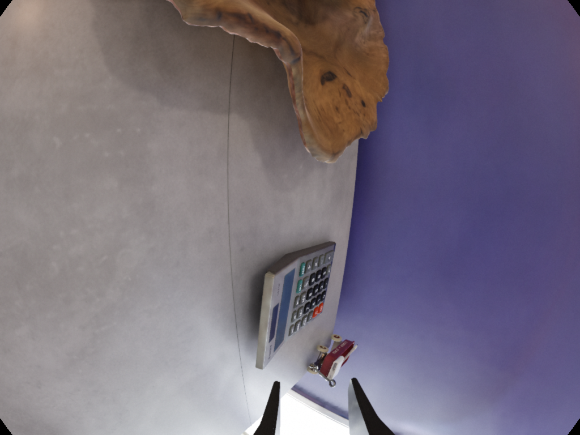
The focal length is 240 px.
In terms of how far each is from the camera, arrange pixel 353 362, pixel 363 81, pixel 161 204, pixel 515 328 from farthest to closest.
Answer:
pixel 353 362
pixel 515 328
pixel 363 81
pixel 161 204

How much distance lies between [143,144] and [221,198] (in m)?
0.063

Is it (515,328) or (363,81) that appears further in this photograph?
(515,328)

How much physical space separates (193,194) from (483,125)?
13.41 inches

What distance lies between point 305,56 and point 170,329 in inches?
8.68

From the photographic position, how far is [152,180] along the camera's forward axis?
0.113 m

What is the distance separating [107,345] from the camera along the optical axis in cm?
10.0

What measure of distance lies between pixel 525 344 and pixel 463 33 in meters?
0.487

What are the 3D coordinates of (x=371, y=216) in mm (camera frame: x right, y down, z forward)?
(128, -1, 366)

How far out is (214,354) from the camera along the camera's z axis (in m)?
0.176

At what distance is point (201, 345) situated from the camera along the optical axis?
0.162m

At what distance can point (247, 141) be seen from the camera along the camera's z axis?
16.2 centimetres

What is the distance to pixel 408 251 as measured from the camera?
340 mm

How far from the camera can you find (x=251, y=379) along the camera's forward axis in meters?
0.229

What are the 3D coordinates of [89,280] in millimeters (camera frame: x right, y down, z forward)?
(-102, 32, 91)

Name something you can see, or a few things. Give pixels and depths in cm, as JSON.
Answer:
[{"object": "red toy wagon", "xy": [341, 348], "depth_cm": 36.4}, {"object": "grey calculator", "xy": [302, 301], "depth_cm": 24.1}]

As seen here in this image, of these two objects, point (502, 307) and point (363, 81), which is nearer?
point (363, 81)

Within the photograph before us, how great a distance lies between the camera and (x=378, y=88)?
22.2cm
